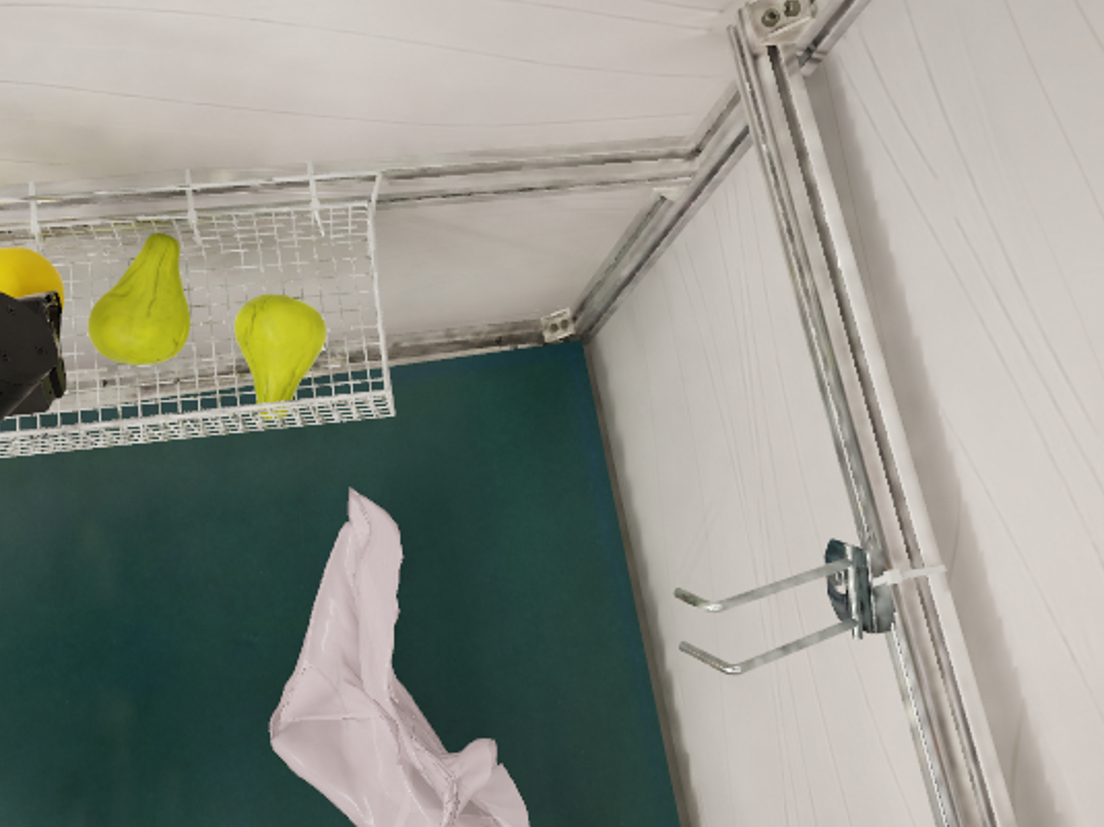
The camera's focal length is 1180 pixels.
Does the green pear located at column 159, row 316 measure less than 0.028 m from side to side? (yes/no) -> no
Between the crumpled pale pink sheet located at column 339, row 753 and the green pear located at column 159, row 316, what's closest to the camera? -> The green pear, I think.
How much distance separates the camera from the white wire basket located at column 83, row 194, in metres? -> About 0.777 m.
